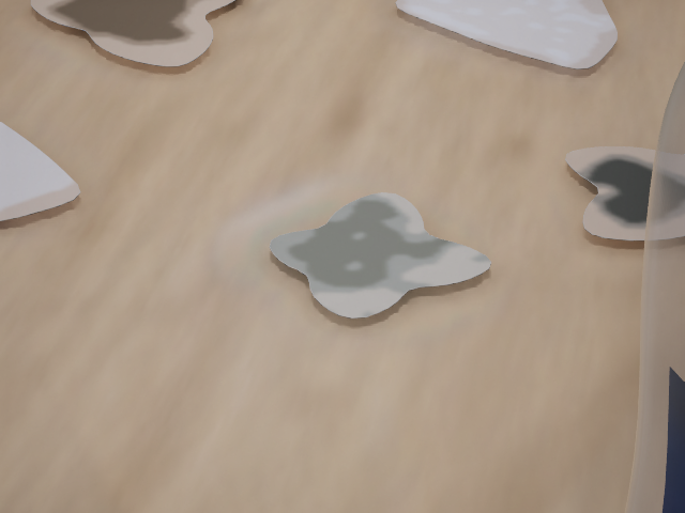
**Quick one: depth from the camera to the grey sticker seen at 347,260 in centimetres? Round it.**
approximately 45 cm

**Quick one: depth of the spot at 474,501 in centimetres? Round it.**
approximately 38 cm

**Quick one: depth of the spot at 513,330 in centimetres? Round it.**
approximately 44 cm

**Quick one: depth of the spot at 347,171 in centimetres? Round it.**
approximately 50 cm

